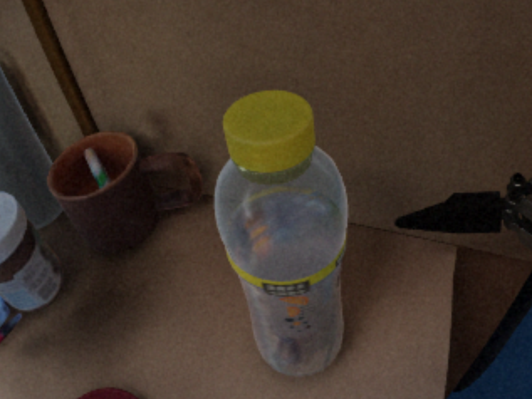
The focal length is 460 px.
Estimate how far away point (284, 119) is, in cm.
19.0
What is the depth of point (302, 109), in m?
0.193
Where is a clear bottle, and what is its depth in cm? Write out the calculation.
Location: (289, 275)
Opposite edges: (236, 272), (343, 254)
Apparent size = sqrt((343 - 236)^2 + (272 - 254)^2) = 109 px
True size ≈ 5.9 cm
Depth = focal length * true size / apparent size = 460 * 5.9 / 109 = 24.9 cm
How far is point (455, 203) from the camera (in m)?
0.228
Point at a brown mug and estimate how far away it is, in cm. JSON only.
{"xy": [135, 210], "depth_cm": 43.0}
